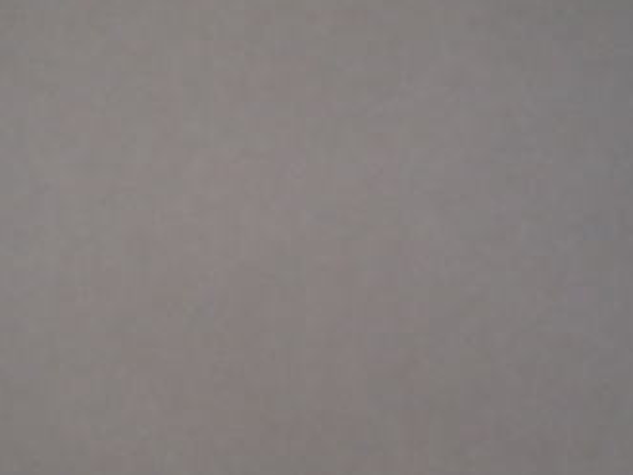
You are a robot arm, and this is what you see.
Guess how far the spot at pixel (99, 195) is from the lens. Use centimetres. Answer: 40.9 cm.
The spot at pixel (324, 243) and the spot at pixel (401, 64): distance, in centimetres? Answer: 5.5 cm.
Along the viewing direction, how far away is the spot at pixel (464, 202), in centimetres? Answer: 39.2 cm.
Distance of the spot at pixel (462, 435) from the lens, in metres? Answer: 0.428 m.
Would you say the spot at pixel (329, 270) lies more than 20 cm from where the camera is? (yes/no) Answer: Yes.
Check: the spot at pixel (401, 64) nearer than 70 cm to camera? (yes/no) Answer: Yes.
